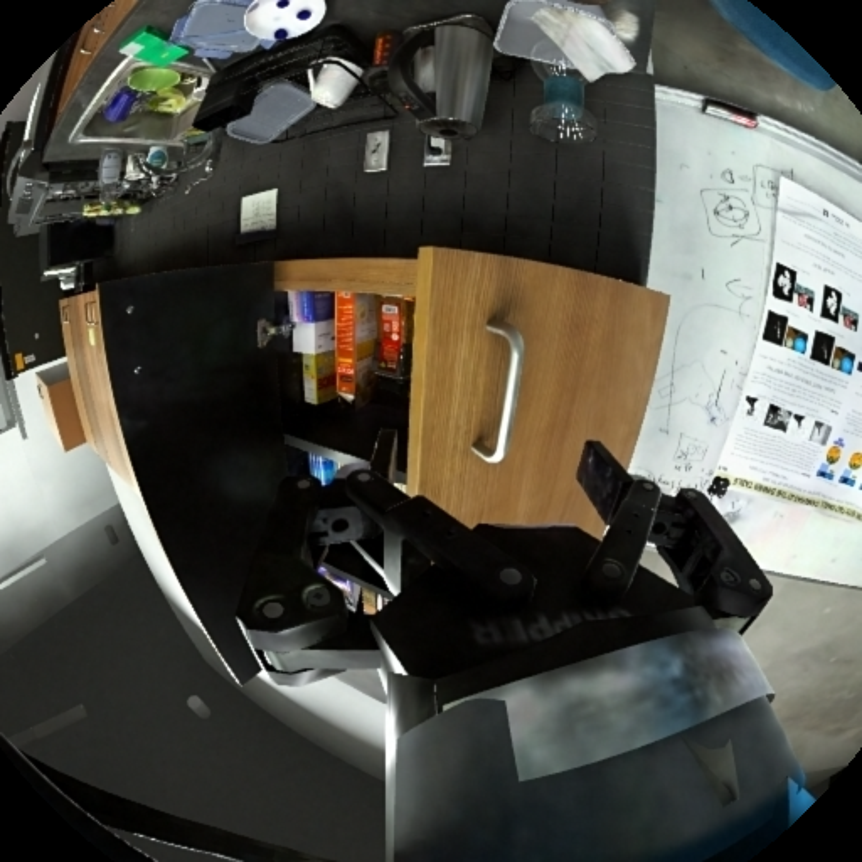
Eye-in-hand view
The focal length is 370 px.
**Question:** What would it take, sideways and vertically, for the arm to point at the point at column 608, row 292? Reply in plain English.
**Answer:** 14.3 centimeters to the right and 6.7 centimeters up, then it's aligned.

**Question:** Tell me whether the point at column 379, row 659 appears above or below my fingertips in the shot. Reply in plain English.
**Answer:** In the shot, the point at column 379, row 659 is below the fingertips.

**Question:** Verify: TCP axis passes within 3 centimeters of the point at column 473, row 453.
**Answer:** no

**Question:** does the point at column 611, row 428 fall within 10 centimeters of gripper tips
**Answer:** no

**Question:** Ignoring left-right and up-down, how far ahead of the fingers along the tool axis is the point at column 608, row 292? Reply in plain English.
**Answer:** The point at column 608, row 292 is 17.5 centimeters ahead.

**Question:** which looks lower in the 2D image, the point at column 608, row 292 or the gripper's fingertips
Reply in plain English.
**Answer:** The gripper's fingertips are lower in the 2D image.

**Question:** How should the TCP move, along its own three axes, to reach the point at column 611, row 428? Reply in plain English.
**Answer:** In the end effector's own frame, reaching the point at column 611, row 428 takes a move of 18.9 centimeters to the right, 9.0 centimeters down and 20.5 centimeters forward.

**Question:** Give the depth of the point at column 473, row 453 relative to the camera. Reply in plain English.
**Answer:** 29.6 centimeters.

